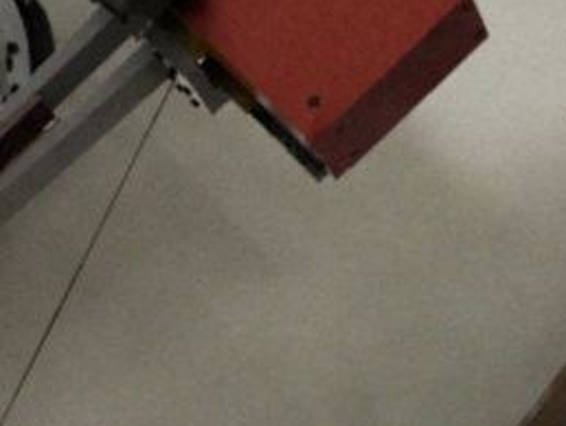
What is the direct line distance between the surface at (119, 75) and the surface at (5, 135)? Use centimeters.
Answer:
4.4
Report the point-to-point distance between the surface at (295, 12) and the surface at (38, 95). Use centimeters.
Answer:
9.6
How far back from the lens is the surface at (119, 75)? Use centimeters.
Answer:
114.7
Tell me how far into the scene the surface at (5, 135) sits, measured from the camera. Use centimeters.
Answer:
115.0
how about the surface at (295, 12), is it farther than 90 cm from the camera
(yes/no)
Answer:
yes
What's the camera's distance to the surface at (38, 95)? Use centimeters.
Answer:
115.4
